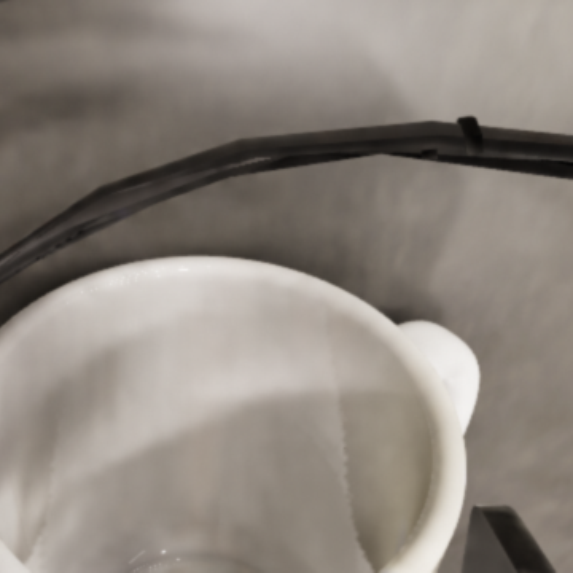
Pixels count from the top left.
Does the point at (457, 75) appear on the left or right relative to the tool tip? Right
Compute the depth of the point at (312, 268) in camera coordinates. Around 151 mm
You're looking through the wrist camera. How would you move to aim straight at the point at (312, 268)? Right 17 mm, up 43 mm
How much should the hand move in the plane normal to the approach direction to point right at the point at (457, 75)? Right 38 mm, up 80 mm
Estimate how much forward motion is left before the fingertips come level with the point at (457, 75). Around 6 mm
